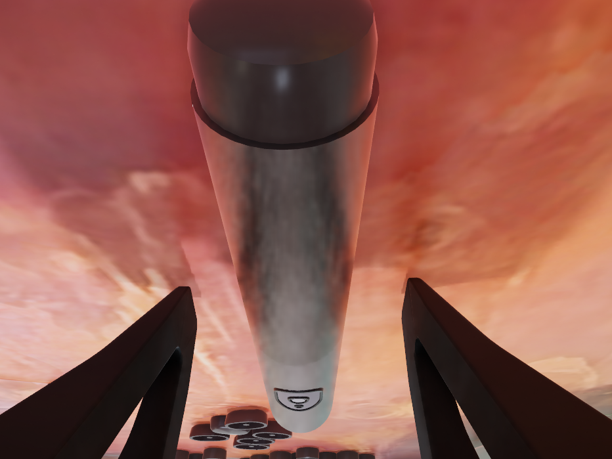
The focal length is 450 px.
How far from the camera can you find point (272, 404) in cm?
14.2

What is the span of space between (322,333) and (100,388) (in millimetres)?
41

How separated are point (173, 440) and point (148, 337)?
0.03m

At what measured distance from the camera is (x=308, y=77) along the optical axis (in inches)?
1.70

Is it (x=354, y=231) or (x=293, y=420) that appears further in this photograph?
(x=293, y=420)

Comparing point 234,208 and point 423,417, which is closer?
point 234,208

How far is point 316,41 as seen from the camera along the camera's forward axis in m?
0.04

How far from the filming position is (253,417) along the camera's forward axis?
207mm

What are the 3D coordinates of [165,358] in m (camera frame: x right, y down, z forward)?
(-0.029, 0.027, 0.094)

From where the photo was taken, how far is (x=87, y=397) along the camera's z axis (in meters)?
0.07

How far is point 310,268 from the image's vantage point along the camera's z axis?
2.71 inches

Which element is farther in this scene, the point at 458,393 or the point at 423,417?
the point at 423,417

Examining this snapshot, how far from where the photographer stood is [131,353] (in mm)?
80

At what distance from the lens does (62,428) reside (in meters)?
0.06

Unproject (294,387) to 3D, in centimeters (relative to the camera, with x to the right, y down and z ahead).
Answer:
(-0.3, 4.0, 11.4)

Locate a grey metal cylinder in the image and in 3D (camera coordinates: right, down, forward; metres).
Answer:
[266,169], at (-0.004, -0.007, 0.051)

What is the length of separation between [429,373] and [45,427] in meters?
0.07

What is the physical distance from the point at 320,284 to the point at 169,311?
0.04 meters
